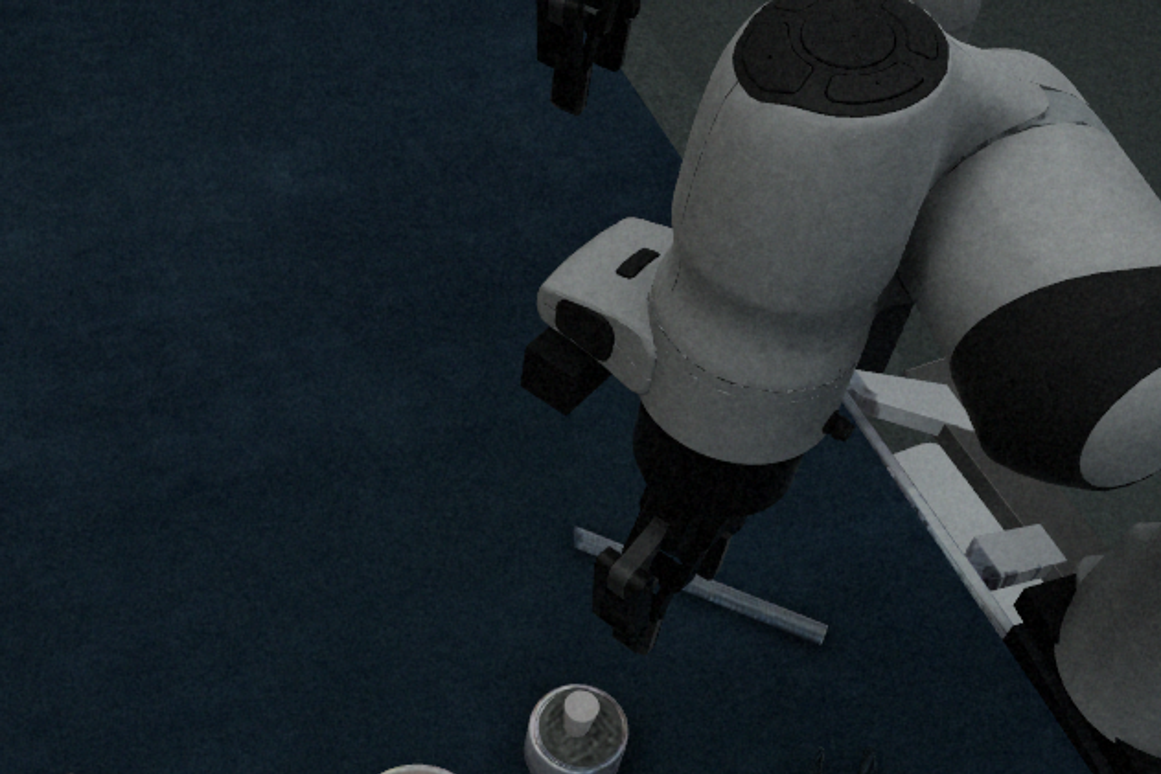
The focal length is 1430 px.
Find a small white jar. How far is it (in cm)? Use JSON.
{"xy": [602, 749], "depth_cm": 86.1}
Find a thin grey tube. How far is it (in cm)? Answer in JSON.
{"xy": [736, 598], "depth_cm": 97.0}
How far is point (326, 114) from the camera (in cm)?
121.0
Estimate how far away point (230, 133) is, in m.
1.174
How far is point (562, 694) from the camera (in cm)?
87.9
